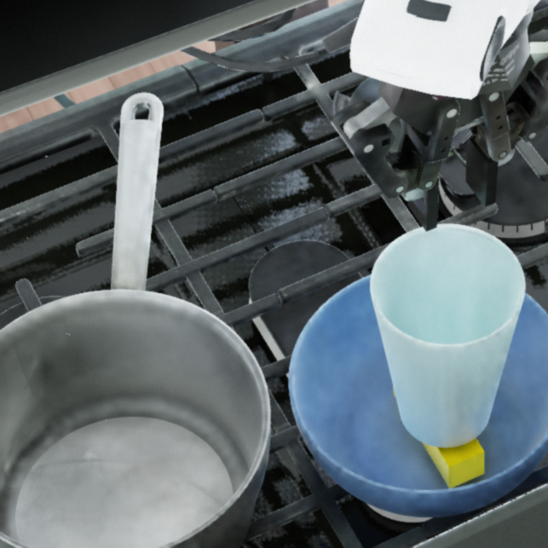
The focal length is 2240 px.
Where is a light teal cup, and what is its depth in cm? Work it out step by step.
Pixel: (419, 297)
Edge pixels: (384, 350), (518, 317)
Size in pixels = √((518 - 384)² + (350 - 317)²) = 138 px
Real size ≈ 8.3 cm
Depth = focal length · real size / size in pixels = 2240 · 8.3 / 138 = 134.7 cm
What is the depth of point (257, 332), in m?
1.534
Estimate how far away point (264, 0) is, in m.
0.590
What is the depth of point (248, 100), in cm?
164.3
